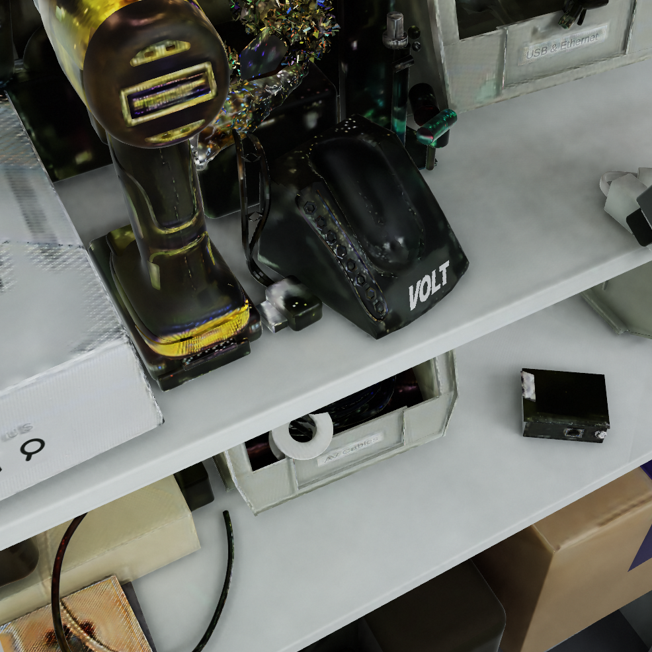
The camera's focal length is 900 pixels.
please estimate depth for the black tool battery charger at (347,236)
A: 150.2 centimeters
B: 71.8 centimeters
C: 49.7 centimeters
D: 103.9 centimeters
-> C
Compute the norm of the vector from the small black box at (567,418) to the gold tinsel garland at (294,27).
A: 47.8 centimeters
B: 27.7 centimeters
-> A
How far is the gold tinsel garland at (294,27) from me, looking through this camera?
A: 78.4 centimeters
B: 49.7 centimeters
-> B
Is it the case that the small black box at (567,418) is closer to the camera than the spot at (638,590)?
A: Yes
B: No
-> A
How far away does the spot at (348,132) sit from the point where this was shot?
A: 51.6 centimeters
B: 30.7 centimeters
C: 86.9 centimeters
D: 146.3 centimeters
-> A
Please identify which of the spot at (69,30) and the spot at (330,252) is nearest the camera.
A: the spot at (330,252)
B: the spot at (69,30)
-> B
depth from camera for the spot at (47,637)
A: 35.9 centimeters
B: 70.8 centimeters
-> B
